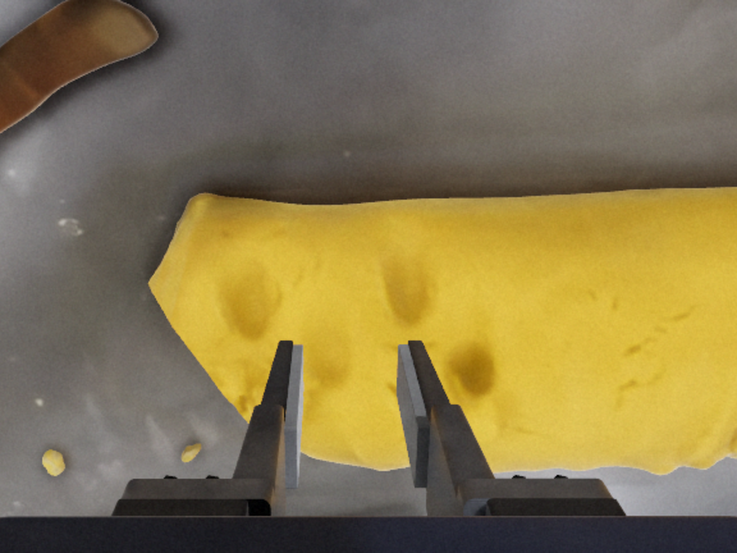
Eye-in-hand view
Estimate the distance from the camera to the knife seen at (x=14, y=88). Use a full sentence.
The knife seen at (x=14, y=88) appears at a camera distance of 30.3 cm.
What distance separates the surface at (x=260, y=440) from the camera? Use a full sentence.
From where the picture was taken, the surface at (x=260, y=440) is about 14.8 cm away.
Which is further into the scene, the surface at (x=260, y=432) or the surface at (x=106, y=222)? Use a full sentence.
In this photo, of the surface at (x=260, y=432) and the surface at (x=106, y=222), the more distant one is the surface at (x=106, y=222).
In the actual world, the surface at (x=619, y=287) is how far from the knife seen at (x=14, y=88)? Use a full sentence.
Taking depth into account, the surface at (x=619, y=287) and the knife seen at (x=14, y=88) are 27.8 cm apart.
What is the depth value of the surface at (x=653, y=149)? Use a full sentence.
The distance between the lens and the surface at (x=653, y=149) is 34.0 cm.
